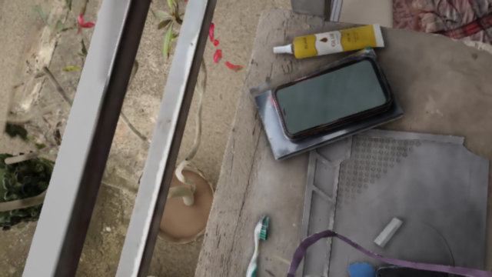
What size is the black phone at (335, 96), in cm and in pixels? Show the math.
True size ≈ 14.7 cm
Edges: (277, 116), (383, 80)
Size in pixels = √((383 - 277)² + (116 - 80)²) = 112 px
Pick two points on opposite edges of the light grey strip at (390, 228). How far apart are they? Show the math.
True size ≈ 4.2 cm
Edges: (378, 244), (398, 219)
Size in pixels = √((398 - 378)² + (244 - 219)²) = 32 px
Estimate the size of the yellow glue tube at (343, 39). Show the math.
True size ≈ 12.3 cm
Edges: (294, 46), (381, 34)
Size in pixels = √((381 - 294)² + (46 - 34)²) = 88 px
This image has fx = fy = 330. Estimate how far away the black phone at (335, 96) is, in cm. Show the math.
Depth = focal length · true size / size in pixels = 330 · 14.7 / 112 = 43.3 cm
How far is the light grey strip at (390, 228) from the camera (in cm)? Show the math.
Depth = focal length · true size / size in pixels = 330 · 4.2 / 32 = 43.3 cm
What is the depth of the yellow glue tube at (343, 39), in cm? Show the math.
Depth = focal length · true size / size in pixels = 330 · 12.3 / 88 = 46.1 cm
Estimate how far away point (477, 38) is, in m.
0.955
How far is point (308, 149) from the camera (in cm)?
45.7
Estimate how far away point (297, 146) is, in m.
0.456
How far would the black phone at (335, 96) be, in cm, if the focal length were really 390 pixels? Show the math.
Depth = focal length · true size / size in pixels = 390 · 14.7 / 112 = 51.2 cm
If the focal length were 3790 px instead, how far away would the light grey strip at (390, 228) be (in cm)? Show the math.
Depth = focal length · true size / size in pixels = 3790 · 4.2 / 32 = 497.4 cm
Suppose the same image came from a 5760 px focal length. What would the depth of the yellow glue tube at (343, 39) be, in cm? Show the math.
Depth = focal length · true size / size in pixels = 5760 · 12.3 / 88 = 805.1 cm
